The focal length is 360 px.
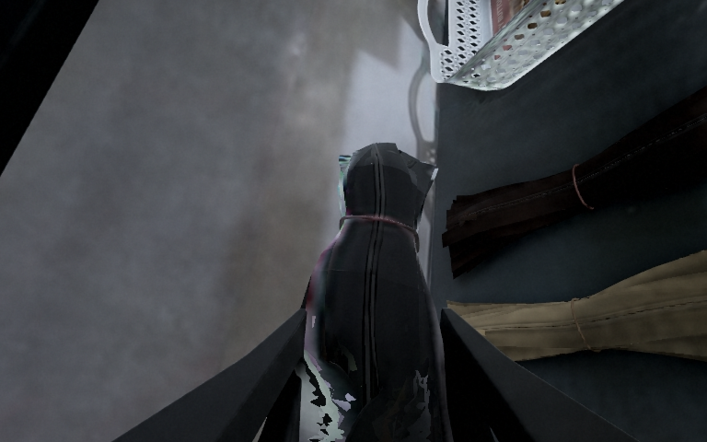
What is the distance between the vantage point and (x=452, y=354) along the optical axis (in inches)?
3.66

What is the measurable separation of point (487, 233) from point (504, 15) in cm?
25.4

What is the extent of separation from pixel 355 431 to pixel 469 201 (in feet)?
0.95

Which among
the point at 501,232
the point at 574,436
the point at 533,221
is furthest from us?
the point at 501,232

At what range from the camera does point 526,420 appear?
2.12 inches

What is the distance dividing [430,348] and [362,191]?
0.07 meters

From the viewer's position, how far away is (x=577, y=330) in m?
0.21

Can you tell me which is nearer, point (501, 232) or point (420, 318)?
point (420, 318)

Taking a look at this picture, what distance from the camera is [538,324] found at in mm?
233

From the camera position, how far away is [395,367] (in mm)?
97

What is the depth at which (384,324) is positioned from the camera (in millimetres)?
101

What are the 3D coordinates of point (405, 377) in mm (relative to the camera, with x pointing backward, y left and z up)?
(-96, -14, -42)

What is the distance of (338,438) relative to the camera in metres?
0.10

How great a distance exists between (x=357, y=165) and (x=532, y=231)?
0.18m

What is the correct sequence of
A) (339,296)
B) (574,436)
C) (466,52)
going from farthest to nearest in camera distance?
(466,52) → (339,296) → (574,436)

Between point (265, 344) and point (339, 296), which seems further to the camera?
point (339, 296)

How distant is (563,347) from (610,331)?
0.114 feet

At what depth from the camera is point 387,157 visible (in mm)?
177

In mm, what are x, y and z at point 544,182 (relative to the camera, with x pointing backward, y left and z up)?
(-265, -145, 29)

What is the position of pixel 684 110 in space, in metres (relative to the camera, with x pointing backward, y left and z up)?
(-0.193, -0.185, 0.062)

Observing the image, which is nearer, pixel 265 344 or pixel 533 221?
pixel 265 344

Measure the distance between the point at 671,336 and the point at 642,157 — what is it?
0.10 m

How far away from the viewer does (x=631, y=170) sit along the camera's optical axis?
0.21 metres
